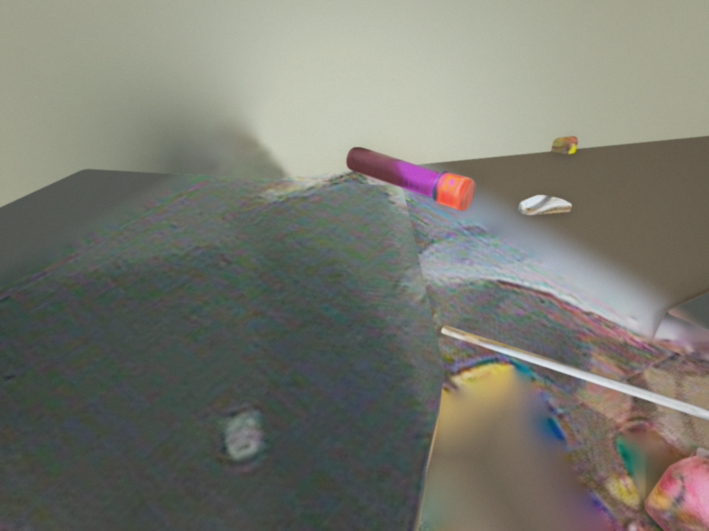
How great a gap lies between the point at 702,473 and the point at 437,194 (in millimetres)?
210

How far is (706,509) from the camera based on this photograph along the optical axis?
210 mm

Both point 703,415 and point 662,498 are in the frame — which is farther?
point 703,415

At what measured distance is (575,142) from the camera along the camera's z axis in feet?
1.370

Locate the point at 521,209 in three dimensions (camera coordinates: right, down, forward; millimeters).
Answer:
(104, -35, 376)

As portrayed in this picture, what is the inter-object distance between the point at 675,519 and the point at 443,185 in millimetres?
215

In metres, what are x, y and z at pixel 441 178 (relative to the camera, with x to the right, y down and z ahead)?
(0.054, -0.054, 0.372)

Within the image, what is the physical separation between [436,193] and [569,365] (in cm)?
13.7

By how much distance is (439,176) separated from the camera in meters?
0.374

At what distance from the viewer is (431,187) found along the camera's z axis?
1.238 feet

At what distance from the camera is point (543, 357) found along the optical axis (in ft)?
0.958

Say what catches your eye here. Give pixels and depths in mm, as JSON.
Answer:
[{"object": "marker", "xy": [395, 169], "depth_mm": 386}, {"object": "small whitish wedge", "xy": [539, 207], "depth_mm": 372}]

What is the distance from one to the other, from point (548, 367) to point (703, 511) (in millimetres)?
92

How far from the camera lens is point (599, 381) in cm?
28.1

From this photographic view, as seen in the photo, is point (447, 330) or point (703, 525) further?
point (447, 330)

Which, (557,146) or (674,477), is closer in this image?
(674,477)

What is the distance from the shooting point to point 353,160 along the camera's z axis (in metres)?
0.399

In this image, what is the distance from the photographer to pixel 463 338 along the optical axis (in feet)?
0.992
